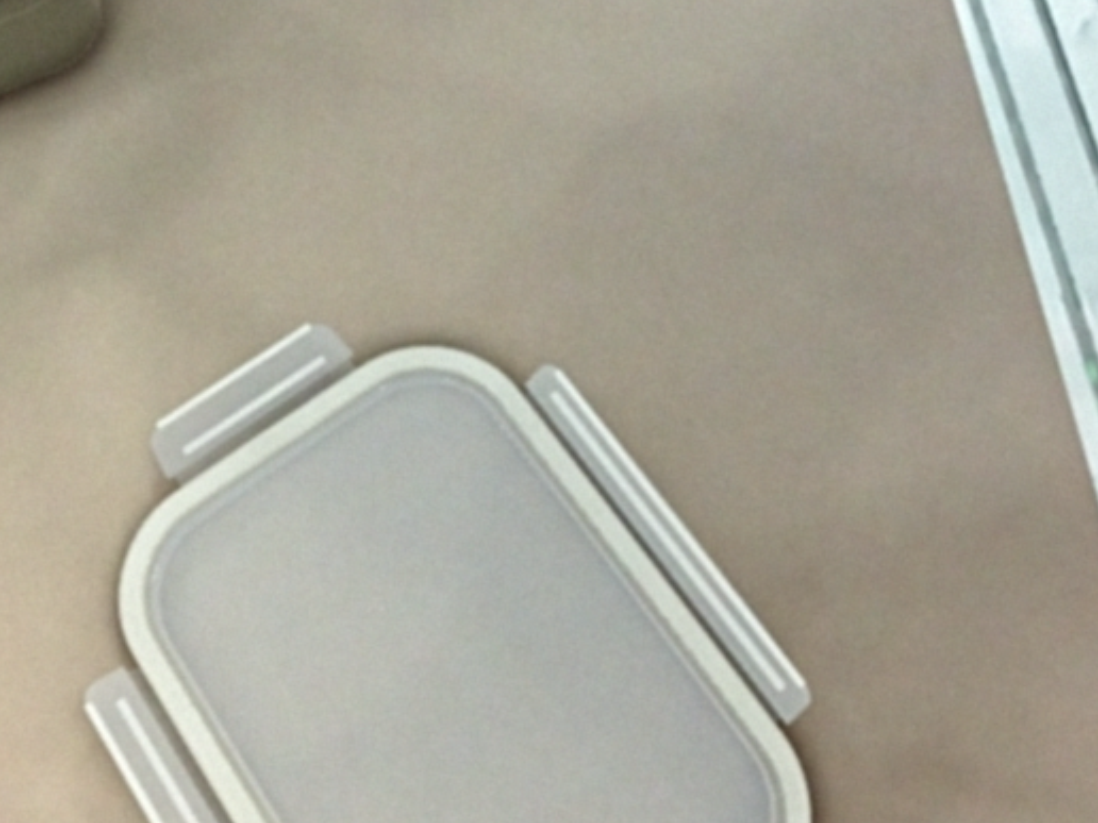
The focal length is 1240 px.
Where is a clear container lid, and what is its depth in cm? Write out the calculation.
Location: (664, 711)
Endpoints: (121, 578), (789, 745)
Size in the image = √((789 − 121)² + (745 − 578)²) = 689 px
True size ≈ 19.2 cm
Distance from the camera = focal length × true size ÷ size in the image = 1240 × 19.2 ÷ 689 = 34.6 cm
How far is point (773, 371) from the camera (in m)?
0.386
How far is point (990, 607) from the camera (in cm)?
36.1
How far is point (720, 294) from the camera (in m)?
0.395
